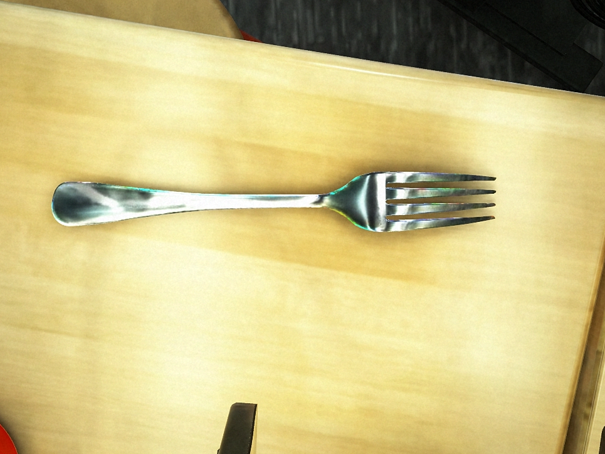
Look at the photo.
<question>Depth to the silver fork located at column 82, row 203, please.
A: 0.561 metres B: 0.272 metres</question>
<answer>B</answer>
<question>The silver fork located at column 82, row 203 is how far from point column 292, row 219?
A: 0.053 metres B: 0.028 metres C: 0.098 metres D: 0.015 metres</question>
<answer>C</answer>
<question>What depth would a depth sensor at the camera report for point column 448, row 27?
A: 2.583 metres B: 0.263 metres C: 0.564 metres D: 1.207 metres</question>
<answer>D</answer>
<question>is point column 11, row 397 further away than 0.2 metres from cam
A: Yes B: No</question>
<answer>A</answer>
<question>What's the camera depth reading for point column 580, row 324?
A: 0.083 metres B: 0.278 metres C: 0.152 metres</question>
<answer>B</answer>
